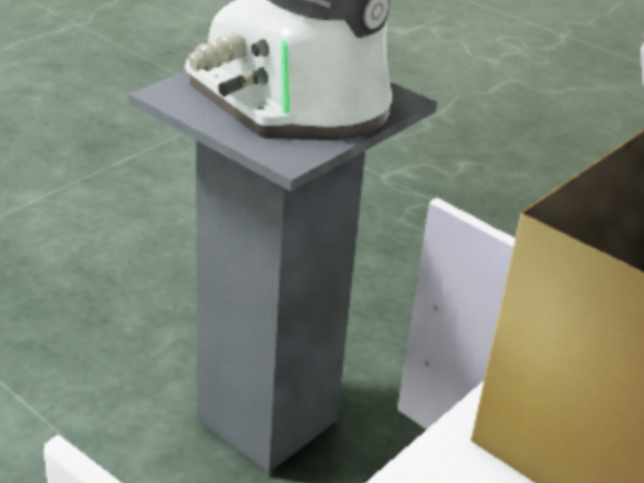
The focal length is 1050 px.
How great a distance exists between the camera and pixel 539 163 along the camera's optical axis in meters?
1.981

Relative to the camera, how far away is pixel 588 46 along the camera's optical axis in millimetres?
2425

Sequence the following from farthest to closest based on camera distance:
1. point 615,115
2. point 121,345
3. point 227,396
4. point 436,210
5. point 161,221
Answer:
point 615,115, point 161,221, point 121,345, point 227,396, point 436,210

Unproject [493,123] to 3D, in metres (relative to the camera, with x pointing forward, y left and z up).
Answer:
(2.097, -0.337, 0.234)

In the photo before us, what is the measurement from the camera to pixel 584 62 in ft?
7.717

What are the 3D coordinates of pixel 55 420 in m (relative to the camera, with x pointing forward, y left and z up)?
(1.354, 0.347, -0.233)

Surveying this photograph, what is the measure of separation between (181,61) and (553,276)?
1.723 m

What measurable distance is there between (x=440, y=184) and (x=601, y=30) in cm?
85.1

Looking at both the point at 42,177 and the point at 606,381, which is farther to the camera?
the point at 42,177

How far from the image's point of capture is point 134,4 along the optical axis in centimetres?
246.4

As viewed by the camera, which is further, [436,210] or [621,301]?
[436,210]

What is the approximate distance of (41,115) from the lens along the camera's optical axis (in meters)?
2.003

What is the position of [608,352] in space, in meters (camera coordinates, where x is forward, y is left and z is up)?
(0.613, -0.163, -0.064)

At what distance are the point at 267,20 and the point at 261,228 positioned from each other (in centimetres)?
22.3

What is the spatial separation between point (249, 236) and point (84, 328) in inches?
18.78

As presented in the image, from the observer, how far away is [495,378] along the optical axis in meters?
0.683

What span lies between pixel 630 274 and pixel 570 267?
0.037m

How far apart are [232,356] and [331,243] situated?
0.630 ft

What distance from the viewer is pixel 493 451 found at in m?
0.711

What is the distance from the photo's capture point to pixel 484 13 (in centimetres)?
254.5

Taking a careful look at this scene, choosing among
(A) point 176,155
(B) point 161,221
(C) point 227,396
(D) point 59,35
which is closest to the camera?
(C) point 227,396

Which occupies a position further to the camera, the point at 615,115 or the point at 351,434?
the point at 615,115

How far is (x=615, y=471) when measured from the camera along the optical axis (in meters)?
0.645
